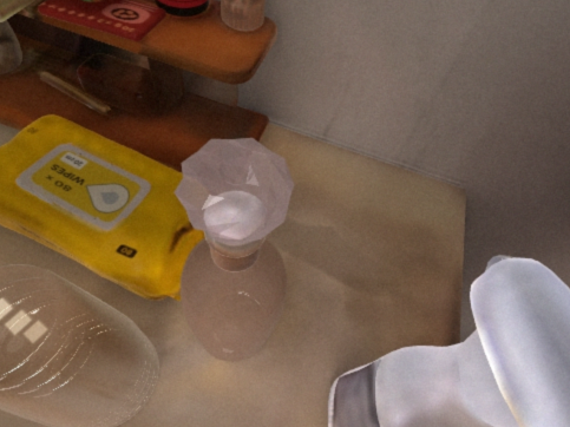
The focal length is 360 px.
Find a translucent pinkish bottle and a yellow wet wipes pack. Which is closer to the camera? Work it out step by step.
Translucent pinkish bottle: pixel (225, 297), depth ≈ 20.6 cm
Yellow wet wipes pack: pixel (119, 222), depth ≈ 30.9 cm
Depths: 20.6 < 30.9
Closer to the camera: translucent pinkish bottle
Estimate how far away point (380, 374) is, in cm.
20.4
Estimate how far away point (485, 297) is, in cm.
12.7
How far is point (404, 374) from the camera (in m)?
0.181
